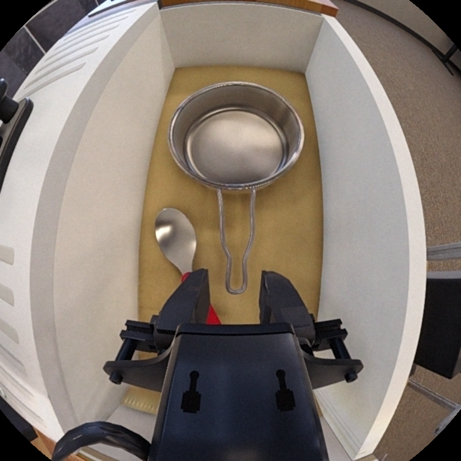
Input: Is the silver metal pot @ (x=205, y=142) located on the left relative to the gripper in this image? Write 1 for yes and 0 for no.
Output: 1
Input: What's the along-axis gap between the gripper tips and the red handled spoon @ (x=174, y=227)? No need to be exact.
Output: roughly 4 centimetres
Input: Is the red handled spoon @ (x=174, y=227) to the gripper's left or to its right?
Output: left
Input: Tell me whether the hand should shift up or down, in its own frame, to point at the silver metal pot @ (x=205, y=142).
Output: up
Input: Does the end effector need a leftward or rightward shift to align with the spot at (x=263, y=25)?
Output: right
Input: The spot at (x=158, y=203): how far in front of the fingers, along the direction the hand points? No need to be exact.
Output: roughly 6 centimetres
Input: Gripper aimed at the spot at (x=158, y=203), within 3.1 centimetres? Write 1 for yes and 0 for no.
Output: 0
